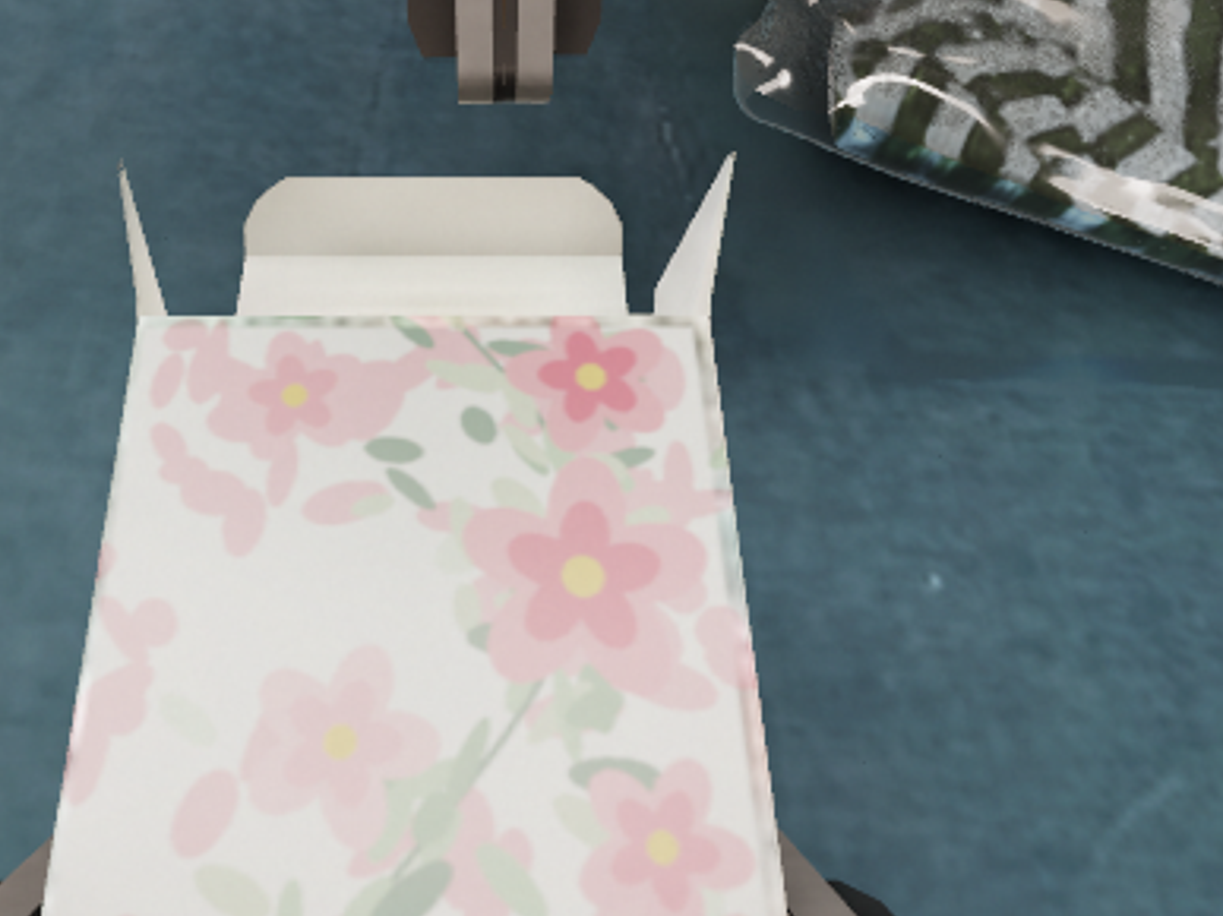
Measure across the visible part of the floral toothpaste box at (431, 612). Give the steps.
True size: about 5.8 cm
Opposite edges: (92, 612), (748, 612)
Size in the image = 748 - 92 = 656 px
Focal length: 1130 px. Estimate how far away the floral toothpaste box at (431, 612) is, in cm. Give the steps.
Depth = focal length * true size / size in the image = 1130 * 5.8 / 656 = 10.0 cm
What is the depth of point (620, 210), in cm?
31.4
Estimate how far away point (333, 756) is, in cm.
9.3
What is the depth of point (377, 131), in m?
0.331
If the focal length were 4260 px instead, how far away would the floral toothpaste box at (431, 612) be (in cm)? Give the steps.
Depth = focal length * true size / size in the image = 4260 * 5.8 / 656 = 37.7 cm
